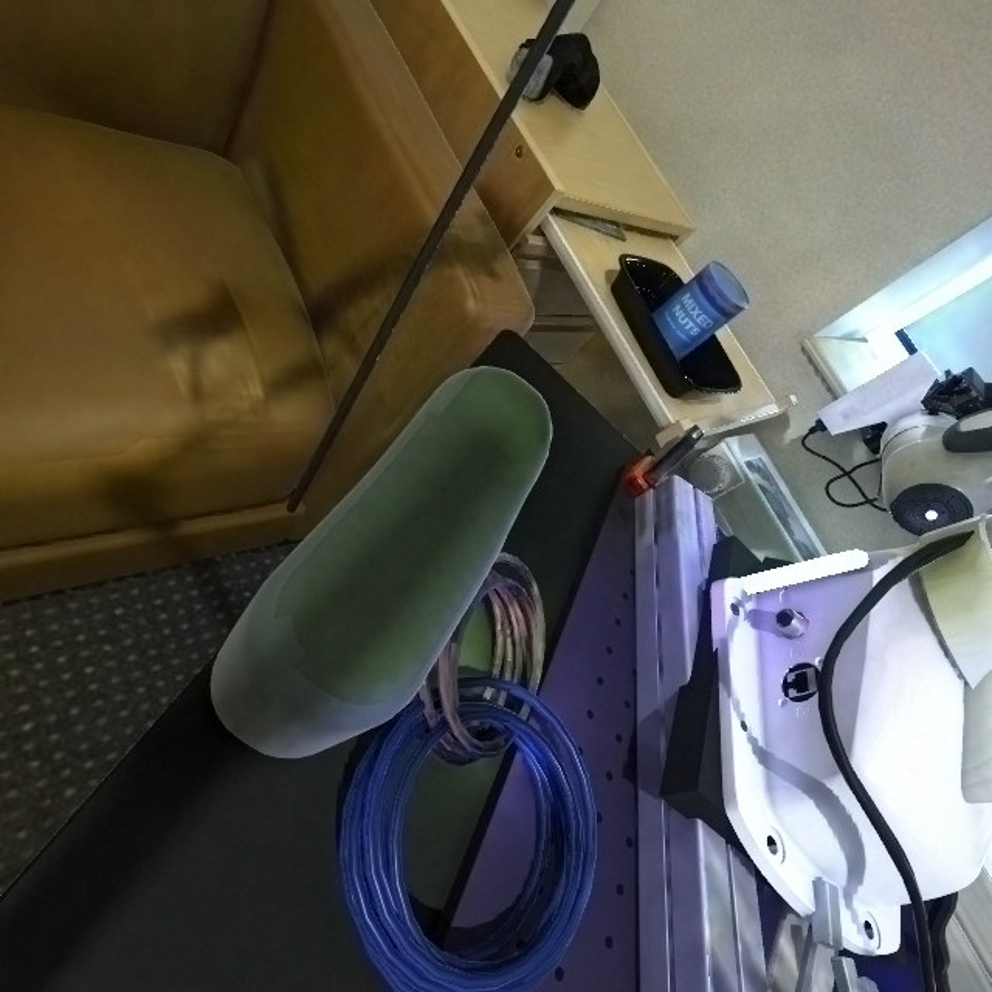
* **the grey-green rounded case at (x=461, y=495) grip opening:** 6 centimeters
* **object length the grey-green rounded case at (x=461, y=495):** 18 centimeters
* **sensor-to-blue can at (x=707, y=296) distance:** 72 centimeters
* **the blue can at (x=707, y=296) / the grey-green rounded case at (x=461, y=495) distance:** 61 centimeters
